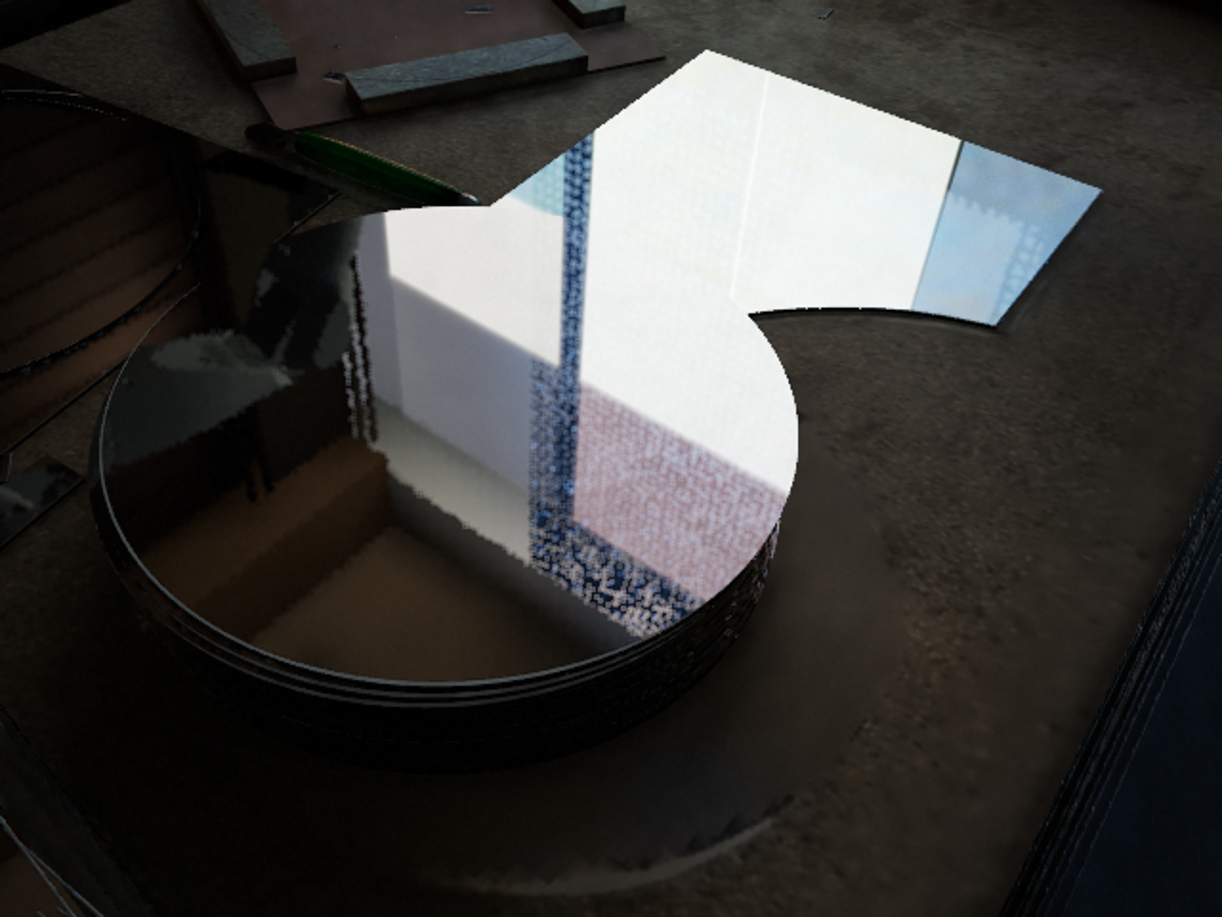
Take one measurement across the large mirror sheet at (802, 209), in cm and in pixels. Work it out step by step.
Physical span ≈ 31.7 cm
Endpoints: (590, 134), (1026, 288)
Span in the image = √((1026 − 590)² + (288 − 134)²) = 462 px
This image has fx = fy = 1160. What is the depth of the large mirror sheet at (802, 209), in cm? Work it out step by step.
Distance = focal length × physical span ÷ span in the image = 1160 × 31.7 ÷ 462 = 79.6 cm
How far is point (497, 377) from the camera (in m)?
0.545
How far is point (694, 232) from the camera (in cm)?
75.1
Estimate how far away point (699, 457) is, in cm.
51.5
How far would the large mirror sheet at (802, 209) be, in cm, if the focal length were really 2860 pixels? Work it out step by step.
Distance = focal length × physical span ÷ span in the image = 2860 × 31.7 ÷ 462 = 196.2 cm
